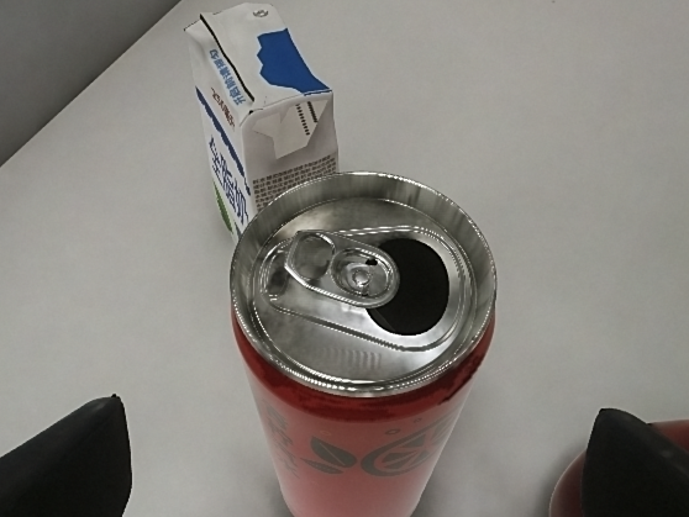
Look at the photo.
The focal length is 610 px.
> gripper pushed 3.8 centimetres where it points... still short of the red soda can?
yes
> gripper pushed 40 centimetres where it points... still short of the point at (609,70)?
no
> gripper pushed 17 centimetres where it points... still short of the point at (367,24)?
yes
> Seen from my wrist camera, is the point at (609,70) above or below my line, and how far in centimeters?
up 6.2
> If the gripper were to line up with the red soda can, would it shift left or right?
right
> What planar move lines the claw up with the point at (367,24), no forward motion in centimeters?
right 0.1, then up 8.9
